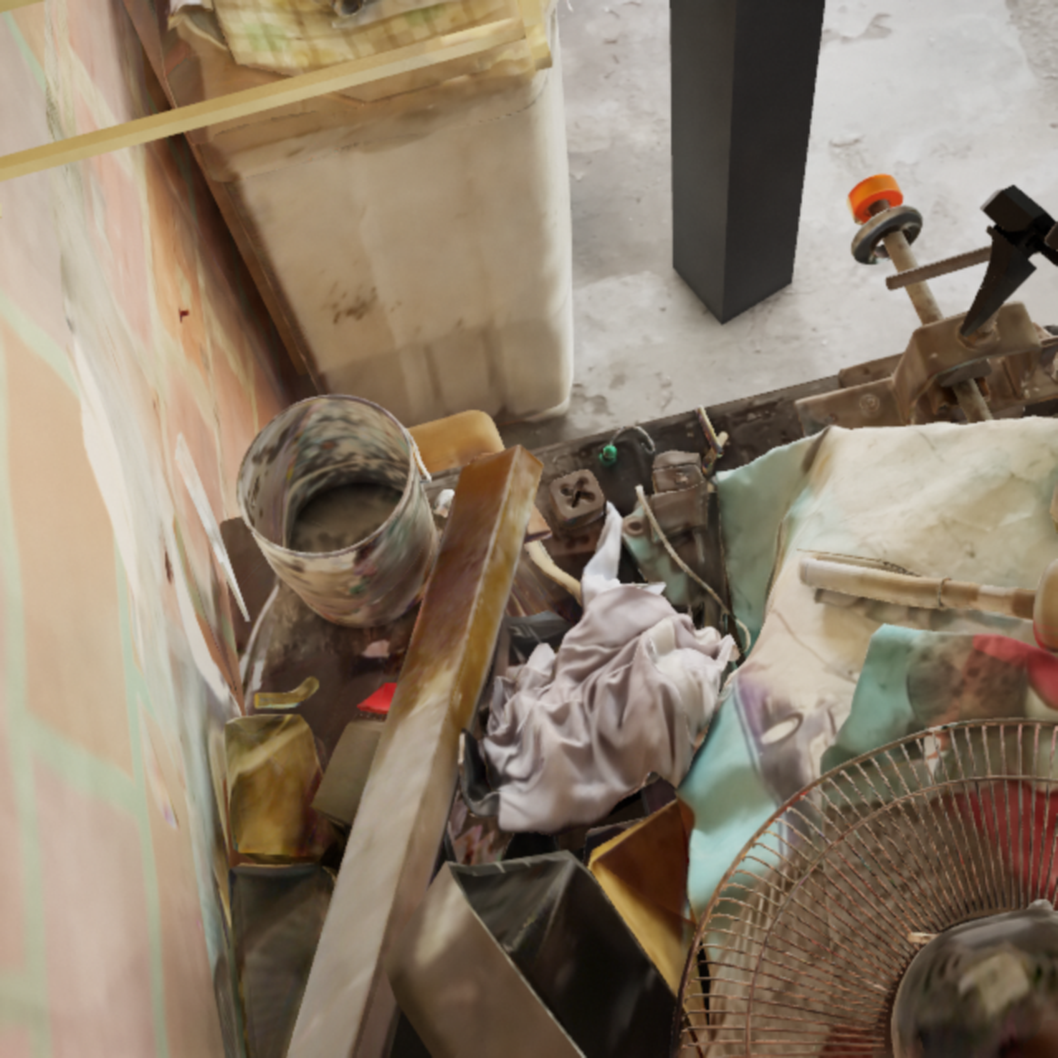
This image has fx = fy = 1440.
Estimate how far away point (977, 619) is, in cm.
106.6
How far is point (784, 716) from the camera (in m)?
1.090
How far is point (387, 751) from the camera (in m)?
1.182
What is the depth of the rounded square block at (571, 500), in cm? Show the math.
Actual size ≈ 5.1 cm
Opposite edges: (552, 509), (601, 489)
Size in the image = √((601 - 552)² + (509 - 489)²) = 53 px
Depth = focal length × actual size / size in the image = 1440 × 5.1 / 53 = 138.6 cm
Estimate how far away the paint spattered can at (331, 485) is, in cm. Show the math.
Actual size ≈ 22.5 cm
Opposite edges: (286, 408), (406, 612)
Size in the image = √((406 - 286)² + (612 - 408)²) = 237 px
Depth = focal length × actual size / size in the image = 1440 × 22.5 / 237 = 136.7 cm
